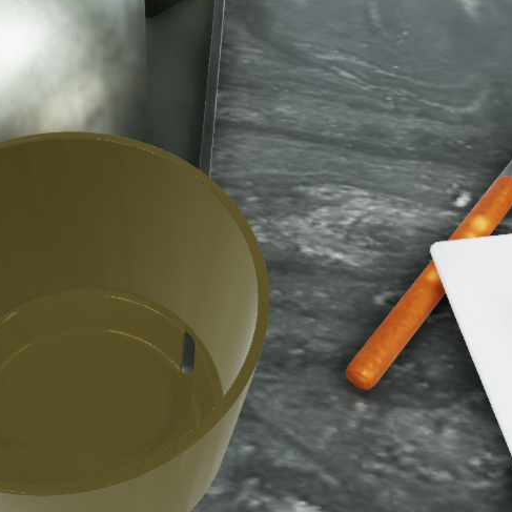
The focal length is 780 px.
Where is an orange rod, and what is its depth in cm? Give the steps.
Location: (400, 320)
Endpoints: (386, 317), (412, 337)
Size in pixels = √((412 − 386)² + (337 − 317)²) = 33 px
Actual size ≈ 1.2 cm
Distance = focal length × actual size ÷ size in pixels = 780 × 1.2 ÷ 33 = 28.4 cm
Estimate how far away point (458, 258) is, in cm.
30.6
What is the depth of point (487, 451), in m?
0.281
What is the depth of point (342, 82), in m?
0.382
